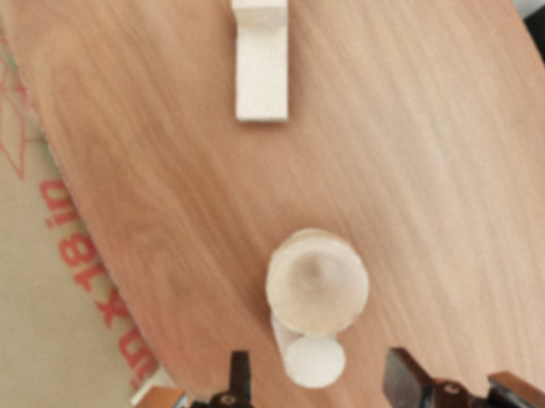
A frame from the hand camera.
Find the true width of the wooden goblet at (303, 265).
45 mm
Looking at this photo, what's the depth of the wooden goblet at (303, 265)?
206 mm
